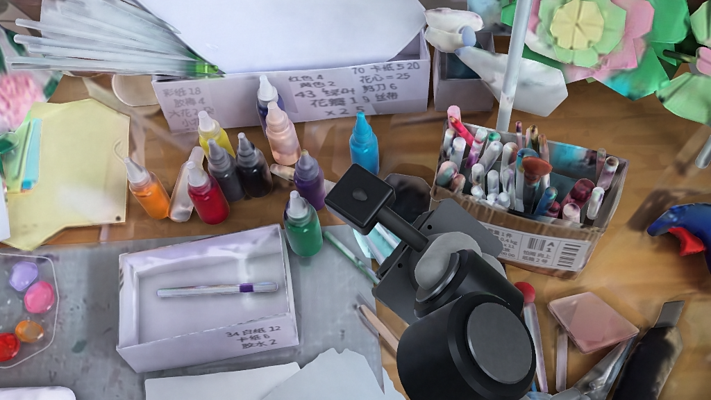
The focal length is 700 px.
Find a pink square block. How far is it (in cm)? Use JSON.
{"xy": [601, 331], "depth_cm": 69.6}
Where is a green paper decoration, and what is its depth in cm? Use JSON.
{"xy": [682, 103], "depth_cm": 73.7}
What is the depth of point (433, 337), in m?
0.388
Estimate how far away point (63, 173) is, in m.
0.838
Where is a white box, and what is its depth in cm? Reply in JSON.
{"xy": [203, 262], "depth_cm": 75.8}
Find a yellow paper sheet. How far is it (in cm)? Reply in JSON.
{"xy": [81, 180], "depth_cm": 83.2}
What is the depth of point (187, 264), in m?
0.755
